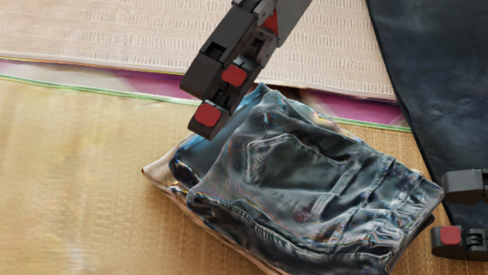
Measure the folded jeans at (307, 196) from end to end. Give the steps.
Real size ≈ 30.6 cm
Endpoints: (222, 148), (403, 251)
Size in the image = √((403 - 222)² + (251 - 148)²) = 208 px
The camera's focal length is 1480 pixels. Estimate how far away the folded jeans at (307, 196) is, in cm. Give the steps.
Depth = focal length × real size / size in the image = 1480 × 30.6 / 208 = 217.7 cm
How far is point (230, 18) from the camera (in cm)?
208.1
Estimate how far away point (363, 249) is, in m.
2.029
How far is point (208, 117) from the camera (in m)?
2.155
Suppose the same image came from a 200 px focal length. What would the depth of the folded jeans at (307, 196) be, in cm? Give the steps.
Depth = focal length × real size / size in the image = 200 × 30.6 / 208 = 29.4 cm
